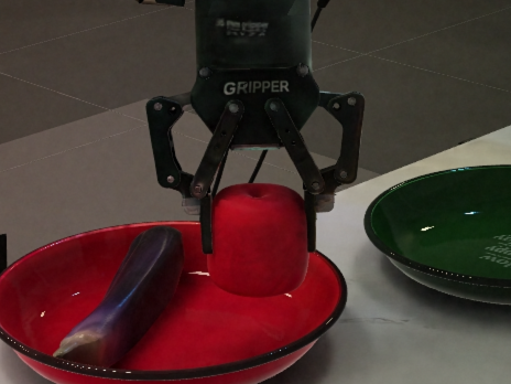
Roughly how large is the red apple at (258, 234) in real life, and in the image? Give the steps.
Real span: about 7.5 cm
Opposite edges: (258, 183), (258, 297)
Span in the image = 297 - 183 = 114 px
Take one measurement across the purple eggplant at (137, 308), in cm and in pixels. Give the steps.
Real span: about 4.0 cm
Opposite edges: (108, 288), (155, 321)
Span in the image = sqrt((155 - 108)^2 + (321 - 288)^2) = 57 px
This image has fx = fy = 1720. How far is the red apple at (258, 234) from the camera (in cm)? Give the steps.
Distance from the camera = focal length * real span / span in the image = 1720 * 7.5 / 114 = 113.2 cm
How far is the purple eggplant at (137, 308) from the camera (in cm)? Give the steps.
Distance from the camera = focal length * real span / span in the image = 1720 * 4.0 / 57 = 120.7 cm
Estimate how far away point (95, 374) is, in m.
1.067
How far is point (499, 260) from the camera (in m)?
1.269
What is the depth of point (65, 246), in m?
1.261
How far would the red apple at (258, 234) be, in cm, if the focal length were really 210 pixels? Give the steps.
Distance from the camera = focal length * real span / span in the image = 210 * 7.5 / 114 = 13.8 cm
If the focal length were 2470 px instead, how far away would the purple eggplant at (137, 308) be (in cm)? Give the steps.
Distance from the camera = focal length * real span / span in the image = 2470 * 4.0 / 57 = 173.3 cm
